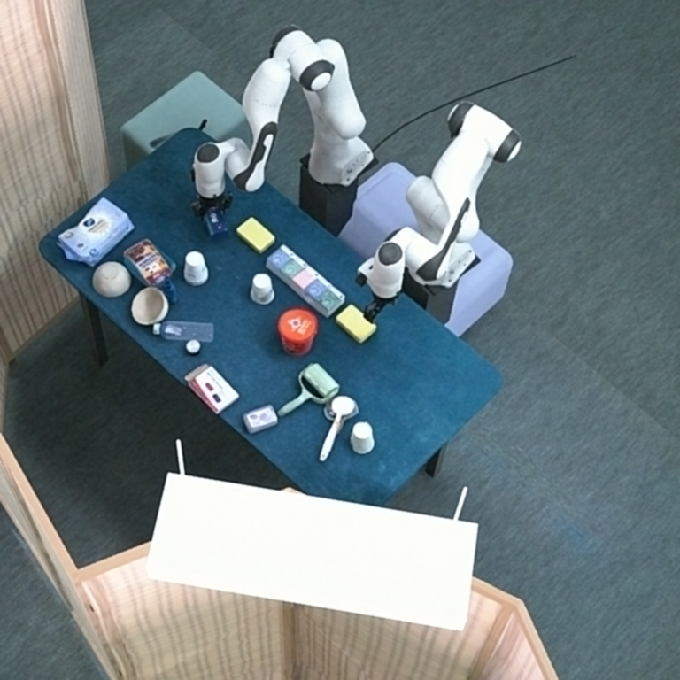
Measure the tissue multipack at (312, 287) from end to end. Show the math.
Actual size ≈ 27.7 cm
Edge pixels: (272, 253), (337, 308)
Size in pixels = sqrt((337 - 272)^2 + (308 - 253)^2) = 85 px
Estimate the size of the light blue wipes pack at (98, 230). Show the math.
Actual size ≈ 23.8 cm
Edge pixels: (67, 258), (122, 210)
Size in pixels = sqrt((122 - 67)^2 + (258 - 210)^2) = 73 px
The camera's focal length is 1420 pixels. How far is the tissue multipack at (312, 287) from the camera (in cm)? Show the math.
Distance = focal length * actual size / size in pixels = 1420 * 27.7 / 85 = 462.8 cm
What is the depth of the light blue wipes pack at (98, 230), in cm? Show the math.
Distance = focal length * actual size / size in pixels = 1420 * 23.8 / 73 = 463.0 cm
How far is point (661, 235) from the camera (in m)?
5.585
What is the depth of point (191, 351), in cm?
435.3
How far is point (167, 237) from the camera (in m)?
4.582
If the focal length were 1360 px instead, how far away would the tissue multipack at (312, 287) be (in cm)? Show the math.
Distance = focal length * actual size / size in pixels = 1360 * 27.7 / 85 = 443.2 cm
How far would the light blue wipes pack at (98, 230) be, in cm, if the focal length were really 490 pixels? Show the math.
Distance = focal length * actual size / size in pixels = 490 * 23.8 / 73 = 159.8 cm
